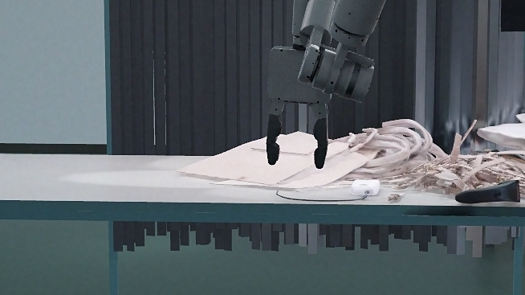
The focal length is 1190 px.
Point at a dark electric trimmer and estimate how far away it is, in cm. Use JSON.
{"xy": [509, 190], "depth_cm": 298.5}
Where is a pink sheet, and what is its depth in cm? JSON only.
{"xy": [257, 168], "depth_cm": 345.9}
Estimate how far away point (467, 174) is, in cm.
315.8
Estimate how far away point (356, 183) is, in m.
3.180
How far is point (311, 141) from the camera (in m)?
3.594
